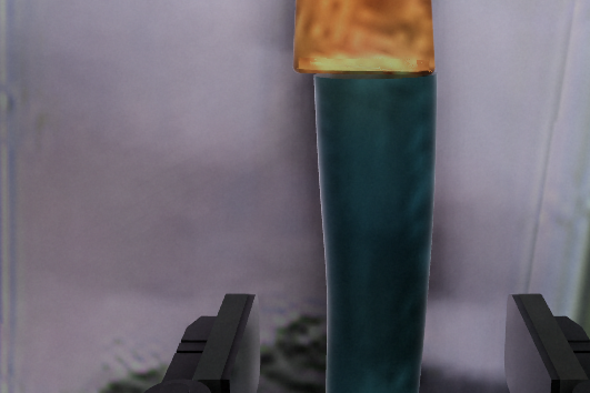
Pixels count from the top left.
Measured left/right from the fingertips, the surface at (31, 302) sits 9.2 cm left.
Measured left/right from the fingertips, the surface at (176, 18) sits 5.0 cm left.
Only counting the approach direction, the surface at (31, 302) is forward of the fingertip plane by 3.1 cm.
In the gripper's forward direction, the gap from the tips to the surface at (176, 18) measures 3.1 cm.
